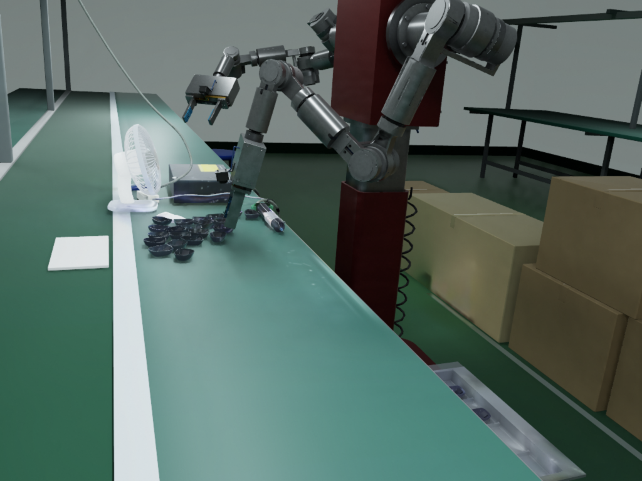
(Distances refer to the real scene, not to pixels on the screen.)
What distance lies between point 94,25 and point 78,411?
1.202 m

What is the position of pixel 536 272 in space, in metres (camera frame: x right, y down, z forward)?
(0.867, 0.127, 2.371)

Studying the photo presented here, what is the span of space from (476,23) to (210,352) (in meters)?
0.718

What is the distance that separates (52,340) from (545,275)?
77.52 inches

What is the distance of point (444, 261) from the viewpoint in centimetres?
299.9

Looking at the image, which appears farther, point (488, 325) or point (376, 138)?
point (488, 325)

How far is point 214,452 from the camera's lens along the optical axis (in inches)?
23.47

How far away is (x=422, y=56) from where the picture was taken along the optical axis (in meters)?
1.058

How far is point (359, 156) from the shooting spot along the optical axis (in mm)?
1114

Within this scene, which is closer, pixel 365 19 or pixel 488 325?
pixel 365 19

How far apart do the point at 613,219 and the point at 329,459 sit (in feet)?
5.766

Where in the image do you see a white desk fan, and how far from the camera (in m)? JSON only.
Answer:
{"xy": [126, 171], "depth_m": 1.415}

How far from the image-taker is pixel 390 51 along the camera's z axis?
124.5 cm

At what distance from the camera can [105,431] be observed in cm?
62.4

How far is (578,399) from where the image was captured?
2.182 m

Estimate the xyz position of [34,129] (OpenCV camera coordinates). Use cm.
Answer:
(-129.6, -50.3, 266.2)

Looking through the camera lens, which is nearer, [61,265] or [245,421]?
[245,421]

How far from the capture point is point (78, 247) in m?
1.165

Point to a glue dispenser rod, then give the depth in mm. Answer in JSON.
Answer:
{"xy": [276, 224], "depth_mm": 1343}
